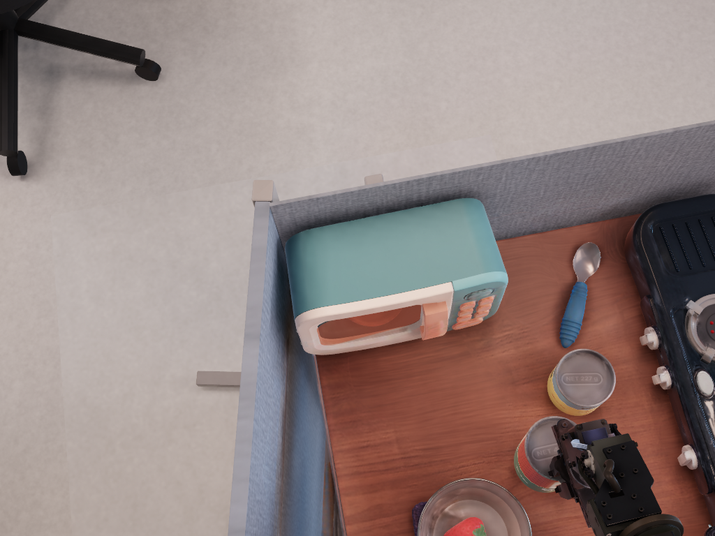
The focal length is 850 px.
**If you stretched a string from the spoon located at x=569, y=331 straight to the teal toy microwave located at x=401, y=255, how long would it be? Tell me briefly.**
Close to 24.8 centimetres.

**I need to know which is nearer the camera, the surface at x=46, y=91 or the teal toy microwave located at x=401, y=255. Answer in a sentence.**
Pretty sure it's the teal toy microwave located at x=401, y=255.

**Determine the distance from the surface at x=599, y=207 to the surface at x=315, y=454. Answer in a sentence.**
I get 68.3 centimetres.

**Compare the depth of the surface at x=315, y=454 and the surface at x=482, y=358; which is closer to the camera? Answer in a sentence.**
It looks like the surface at x=482, y=358 is nearer.

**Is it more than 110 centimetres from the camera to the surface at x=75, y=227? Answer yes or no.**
yes

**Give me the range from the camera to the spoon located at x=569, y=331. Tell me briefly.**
Approximately 100.0 centimetres.

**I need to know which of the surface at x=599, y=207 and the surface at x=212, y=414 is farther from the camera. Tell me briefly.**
Probably the surface at x=212, y=414.

